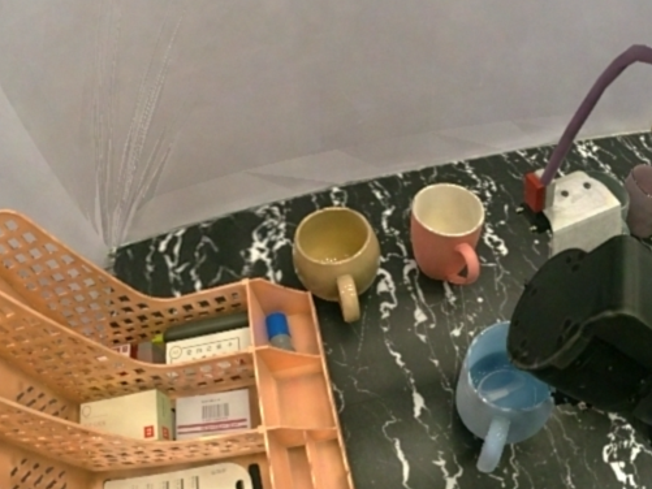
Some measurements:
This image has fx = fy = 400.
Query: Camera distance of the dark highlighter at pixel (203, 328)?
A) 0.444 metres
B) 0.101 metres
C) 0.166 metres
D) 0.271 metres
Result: A)
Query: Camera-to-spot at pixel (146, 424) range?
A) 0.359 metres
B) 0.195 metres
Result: A)
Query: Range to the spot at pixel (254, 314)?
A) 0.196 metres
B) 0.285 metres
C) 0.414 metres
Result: C)
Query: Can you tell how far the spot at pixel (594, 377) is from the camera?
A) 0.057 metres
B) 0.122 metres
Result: B)
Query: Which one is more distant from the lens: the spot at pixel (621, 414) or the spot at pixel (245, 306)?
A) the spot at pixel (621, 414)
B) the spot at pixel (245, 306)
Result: B)
